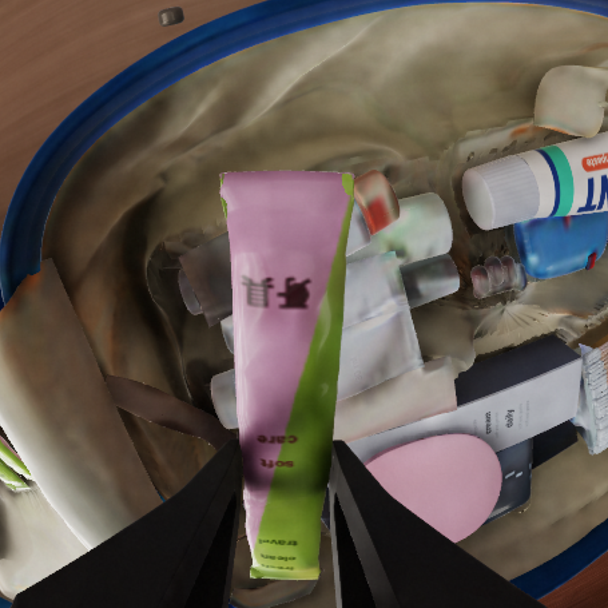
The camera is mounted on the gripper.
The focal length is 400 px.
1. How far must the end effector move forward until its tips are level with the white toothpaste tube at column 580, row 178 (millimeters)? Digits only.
101
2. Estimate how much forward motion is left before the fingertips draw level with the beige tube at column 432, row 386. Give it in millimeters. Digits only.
76
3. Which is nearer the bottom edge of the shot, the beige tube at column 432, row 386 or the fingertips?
the fingertips
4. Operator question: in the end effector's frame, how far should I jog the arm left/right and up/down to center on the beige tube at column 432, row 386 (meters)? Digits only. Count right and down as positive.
0.073, 0.028
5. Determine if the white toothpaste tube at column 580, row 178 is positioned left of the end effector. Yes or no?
no
